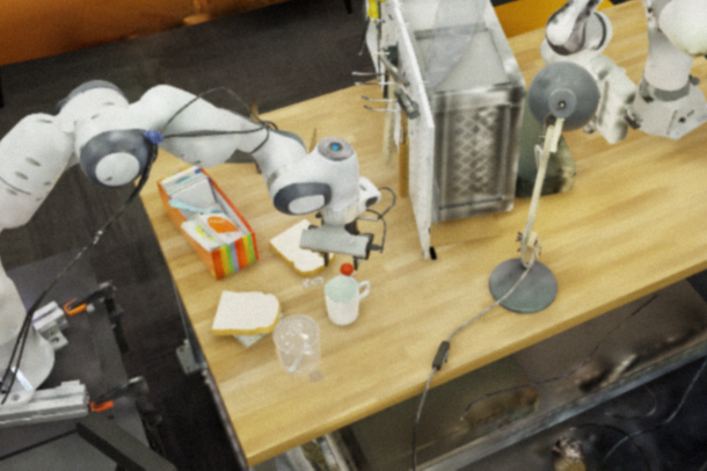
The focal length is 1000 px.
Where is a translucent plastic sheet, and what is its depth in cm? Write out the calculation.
Position in the image: (456, 19)
Endpoints: (437, 9), (479, 21)
Apparent size = sqrt((479 - 437)^2 + (21 - 9)^2) = 44 px
True size: about 10.2 cm
Depth = focal length * true size / apparent size = 1000 * 10.2 / 44 = 231.8 cm
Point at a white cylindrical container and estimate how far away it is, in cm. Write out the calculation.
Position in the image: (342, 299)
Endpoints: (338, 324), (350, 276)
Apparent size = sqrt((350 - 338)^2 + (324 - 276)^2) = 49 px
True size: about 10.4 cm
Depth = focal length * true size / apparent size = 1000 * 10.4 / 49 = 212.2 cm
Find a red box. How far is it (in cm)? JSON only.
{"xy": [238, 250], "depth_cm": 219.6}
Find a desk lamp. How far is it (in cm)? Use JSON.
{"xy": [574, 99], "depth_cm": 191.3}
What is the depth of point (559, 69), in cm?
201.2
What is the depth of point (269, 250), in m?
2.281
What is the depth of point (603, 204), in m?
2.406
